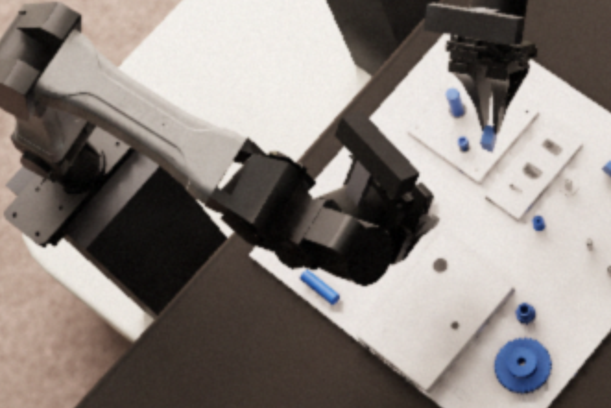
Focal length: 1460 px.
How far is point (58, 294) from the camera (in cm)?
255.4
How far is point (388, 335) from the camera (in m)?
1.603
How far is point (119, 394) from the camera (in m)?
1.645
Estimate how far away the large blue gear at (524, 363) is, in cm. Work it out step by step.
Actual size ≈ 6.2 cm
Edge pixels: (503, 385), (543, 345)
Size in the image = √((543 − 503)² + (385 − 345)²) = 57 px
Distance = focal length × actual size ÷ size in the image = 1460 × 6.2 ÷ 57 = 158.8 cm
